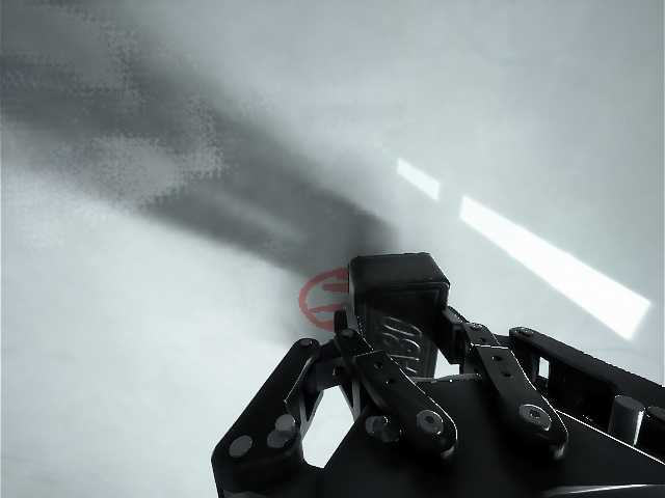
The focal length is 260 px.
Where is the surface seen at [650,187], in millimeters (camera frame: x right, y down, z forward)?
(197, -38, 160)

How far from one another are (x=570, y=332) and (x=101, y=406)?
1.425 ft

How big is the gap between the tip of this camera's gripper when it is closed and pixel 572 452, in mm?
106

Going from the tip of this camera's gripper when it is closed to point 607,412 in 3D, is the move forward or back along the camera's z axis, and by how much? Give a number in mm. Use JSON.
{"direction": "back", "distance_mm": 77}

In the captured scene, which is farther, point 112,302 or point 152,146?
point 112,302

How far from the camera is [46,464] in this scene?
301mm

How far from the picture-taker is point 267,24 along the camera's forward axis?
0.124m

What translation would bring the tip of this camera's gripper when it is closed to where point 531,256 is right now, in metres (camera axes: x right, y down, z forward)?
(0.103, -0.034, 0.017)

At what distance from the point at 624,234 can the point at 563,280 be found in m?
0.045

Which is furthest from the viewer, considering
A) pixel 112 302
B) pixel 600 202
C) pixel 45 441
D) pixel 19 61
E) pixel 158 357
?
pixel 45 441

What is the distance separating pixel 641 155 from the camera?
0.152 metres

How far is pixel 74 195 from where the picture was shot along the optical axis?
0.526 ft

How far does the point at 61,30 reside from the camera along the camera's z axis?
12.4 centimetres

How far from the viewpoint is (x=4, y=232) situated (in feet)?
0.561

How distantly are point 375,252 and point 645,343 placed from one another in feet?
0.834

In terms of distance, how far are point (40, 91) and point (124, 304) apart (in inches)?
5.51

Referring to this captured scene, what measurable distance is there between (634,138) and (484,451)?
195 millimetres

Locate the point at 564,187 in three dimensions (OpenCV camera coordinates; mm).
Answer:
(143, -38, 160)

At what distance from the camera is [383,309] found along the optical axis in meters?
0.137

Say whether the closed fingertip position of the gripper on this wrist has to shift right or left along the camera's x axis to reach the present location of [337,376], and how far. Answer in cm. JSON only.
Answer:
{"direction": "left", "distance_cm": 3.5}

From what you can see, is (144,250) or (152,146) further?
(144,250)

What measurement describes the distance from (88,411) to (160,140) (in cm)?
28.8

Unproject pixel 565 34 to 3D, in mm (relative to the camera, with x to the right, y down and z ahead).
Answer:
(114, -104, 126)

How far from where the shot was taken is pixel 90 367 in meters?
0.230

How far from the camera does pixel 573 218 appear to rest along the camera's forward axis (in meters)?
0.169

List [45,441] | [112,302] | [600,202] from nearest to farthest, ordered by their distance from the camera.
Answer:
[600,202], [112,302], [45,441]

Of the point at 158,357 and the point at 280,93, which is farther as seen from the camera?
the point at 158,357
